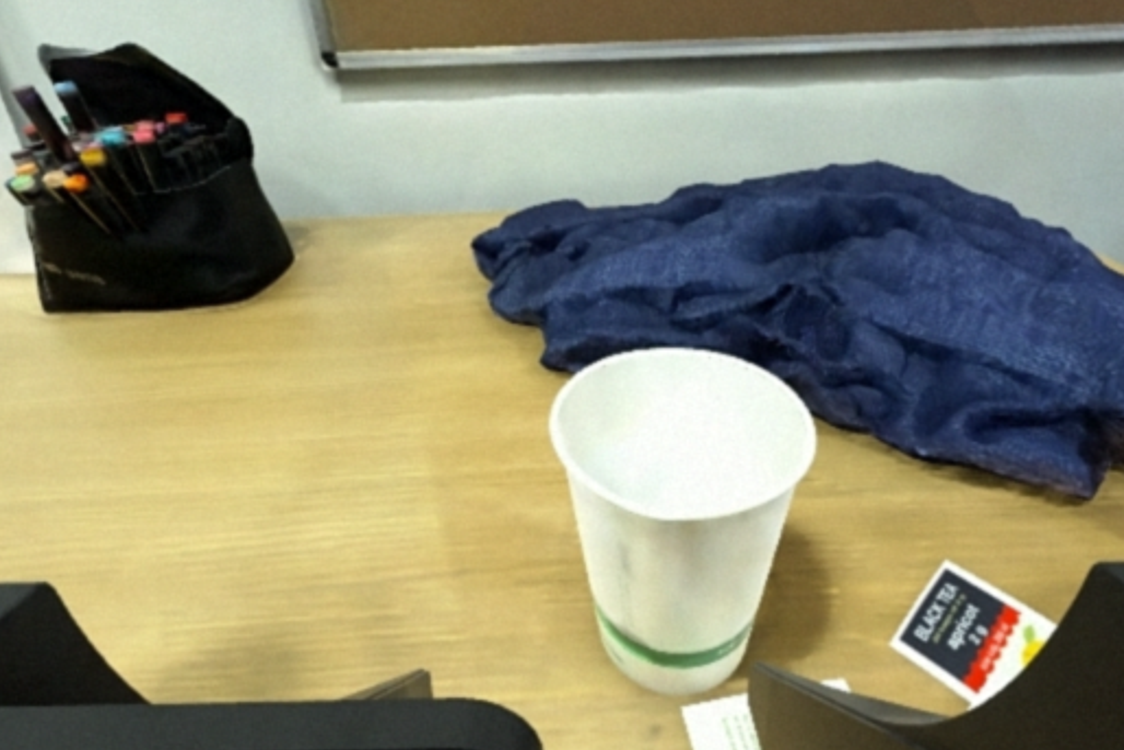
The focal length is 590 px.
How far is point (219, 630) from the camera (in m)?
0.253
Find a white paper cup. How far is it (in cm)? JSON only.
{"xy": [641, 455], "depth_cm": 25.7}
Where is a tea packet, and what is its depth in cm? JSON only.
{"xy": [980, 624], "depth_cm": 24.2}
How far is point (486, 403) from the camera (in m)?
0.392
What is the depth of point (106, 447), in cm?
36.5
